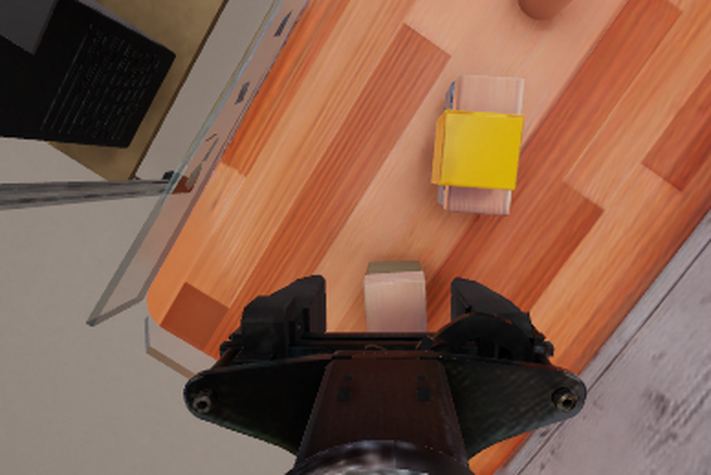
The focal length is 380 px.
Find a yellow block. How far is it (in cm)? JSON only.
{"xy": [457, 147], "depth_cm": 14.3}
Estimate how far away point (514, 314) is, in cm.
11.2
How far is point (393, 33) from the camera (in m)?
0.21
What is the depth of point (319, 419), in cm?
7.3
